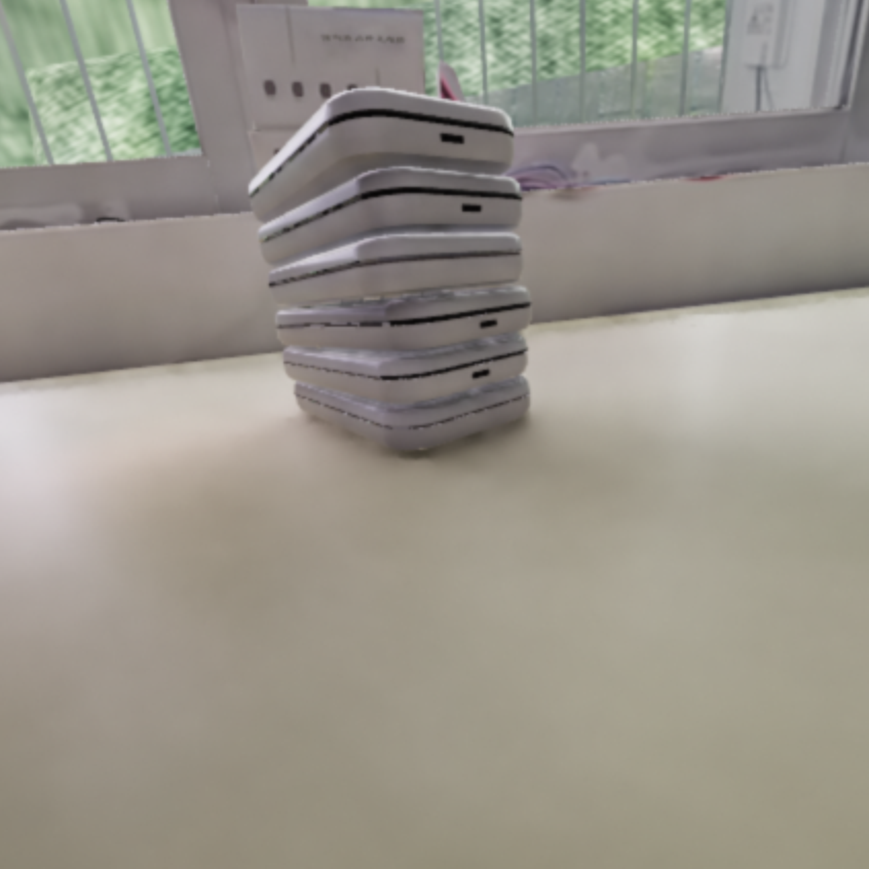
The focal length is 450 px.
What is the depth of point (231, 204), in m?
0.494
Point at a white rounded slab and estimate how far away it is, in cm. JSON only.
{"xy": [370, 251], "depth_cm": 11.6}
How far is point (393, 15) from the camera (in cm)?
33.5
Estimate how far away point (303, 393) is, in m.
0.190
